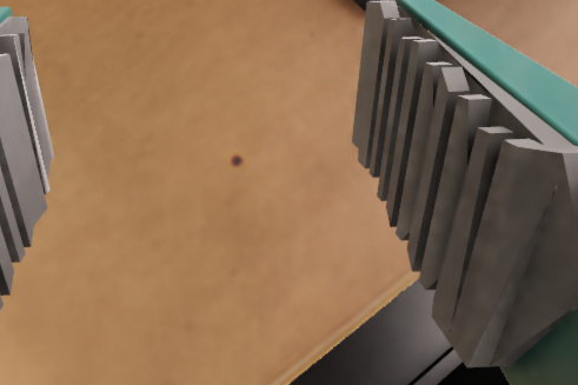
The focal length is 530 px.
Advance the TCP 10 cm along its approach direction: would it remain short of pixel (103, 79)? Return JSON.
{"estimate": true}
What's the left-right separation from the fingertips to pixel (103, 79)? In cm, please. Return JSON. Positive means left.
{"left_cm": 4.5}
